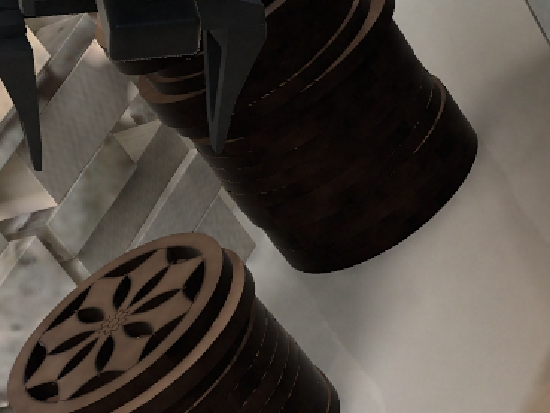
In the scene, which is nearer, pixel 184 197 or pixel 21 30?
pixel 21 30

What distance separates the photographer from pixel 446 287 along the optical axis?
126.0 cm

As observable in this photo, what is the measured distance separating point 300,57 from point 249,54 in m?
0.121

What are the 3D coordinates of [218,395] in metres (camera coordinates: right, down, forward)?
(-0.028, 0.094, 1.157)

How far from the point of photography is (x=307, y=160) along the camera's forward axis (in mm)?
1296

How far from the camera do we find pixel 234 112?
1.276m

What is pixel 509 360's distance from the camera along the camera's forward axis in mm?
1168

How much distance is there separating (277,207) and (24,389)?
0.198 m

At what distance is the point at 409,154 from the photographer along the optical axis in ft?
4.310

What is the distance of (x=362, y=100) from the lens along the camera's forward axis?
1293mm

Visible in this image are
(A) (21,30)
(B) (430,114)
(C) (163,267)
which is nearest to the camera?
(A) (21,30)

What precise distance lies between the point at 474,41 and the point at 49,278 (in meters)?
0.336

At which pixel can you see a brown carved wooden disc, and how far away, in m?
(122, 298), 1.239 m

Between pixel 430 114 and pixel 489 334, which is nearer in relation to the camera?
pixel 489 334

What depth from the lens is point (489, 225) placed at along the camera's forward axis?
1.284 m

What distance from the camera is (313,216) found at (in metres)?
1.318

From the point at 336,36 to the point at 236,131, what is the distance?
77mm

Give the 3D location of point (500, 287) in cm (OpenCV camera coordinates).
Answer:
(11.8, 4.2, 122.7)
